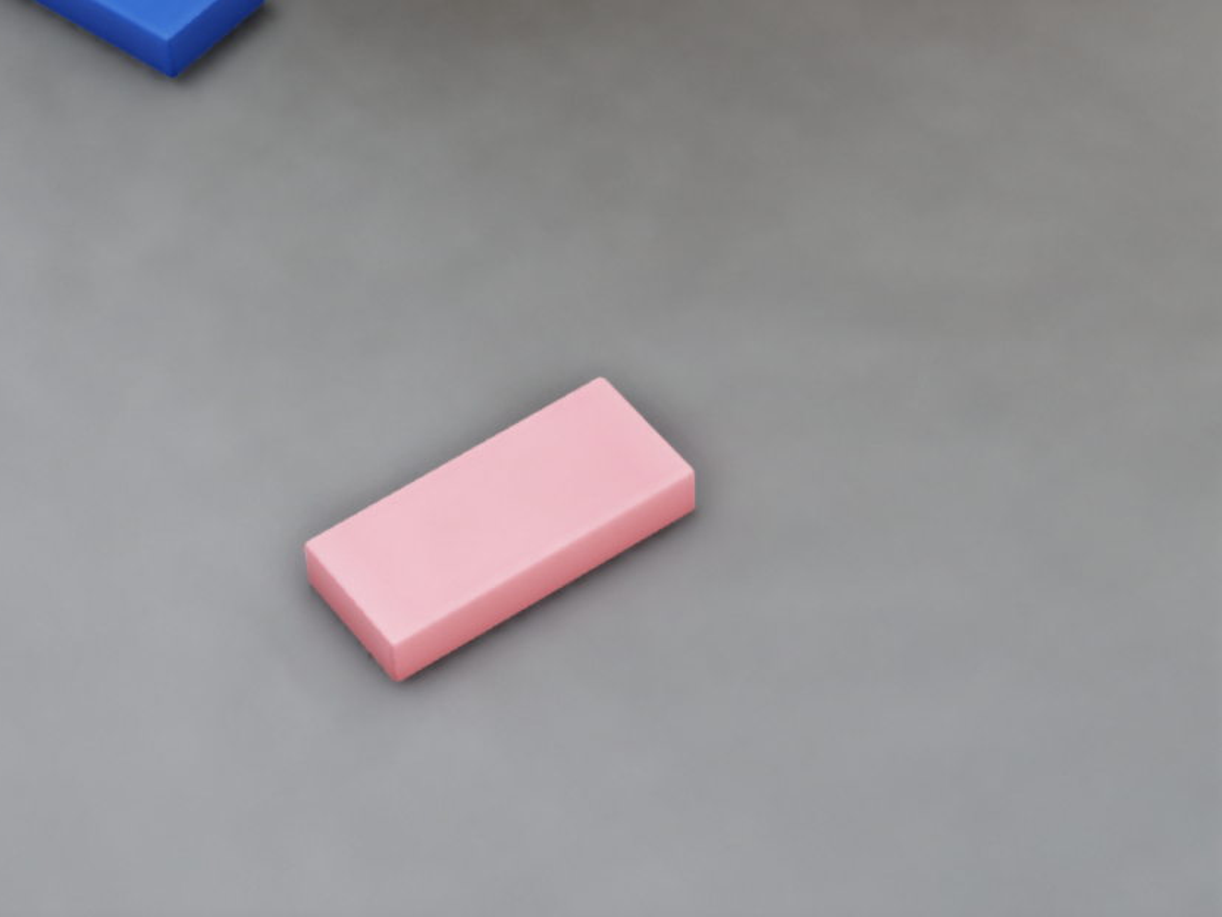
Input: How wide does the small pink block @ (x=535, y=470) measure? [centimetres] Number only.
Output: 2.0
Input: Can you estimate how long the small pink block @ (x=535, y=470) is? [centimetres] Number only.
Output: 4.4
